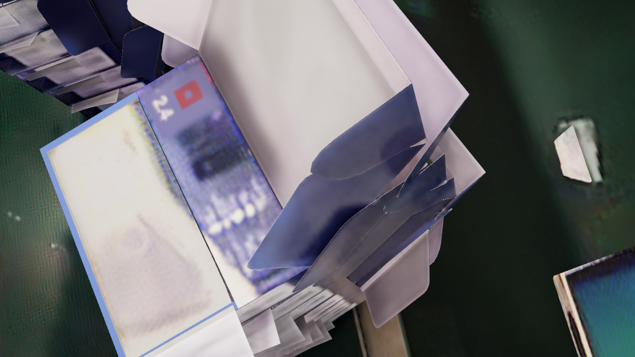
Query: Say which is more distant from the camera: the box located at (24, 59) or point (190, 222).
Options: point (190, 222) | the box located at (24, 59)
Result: the box located at (24, 59)
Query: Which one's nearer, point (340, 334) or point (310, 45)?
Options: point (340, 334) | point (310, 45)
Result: point (310, 45)
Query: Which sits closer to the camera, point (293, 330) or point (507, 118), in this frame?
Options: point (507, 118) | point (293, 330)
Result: point (293, 330)
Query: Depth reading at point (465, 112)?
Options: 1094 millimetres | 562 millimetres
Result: 562 millimetres
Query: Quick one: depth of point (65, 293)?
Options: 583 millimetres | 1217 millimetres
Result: 583 millimetres
